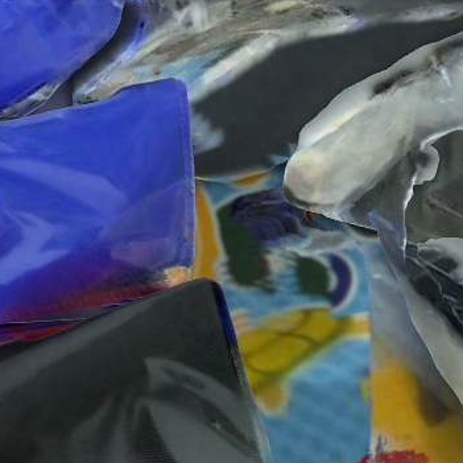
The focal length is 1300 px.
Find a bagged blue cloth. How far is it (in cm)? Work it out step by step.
Pixel: (124, 186)
Edges: (10, 120), (51, 313)
Size in pixels = sqrt((51 - 10)**2 + (313 - 120)**2) = 197 px
Actual size ~ 14.1 cm
Distance = focal length * actual size / size in pixels = 1300 * 14.1 / 197 = 93.0 cm
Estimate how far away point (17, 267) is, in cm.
88.9
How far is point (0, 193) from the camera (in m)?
0.900
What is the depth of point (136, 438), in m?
0.813
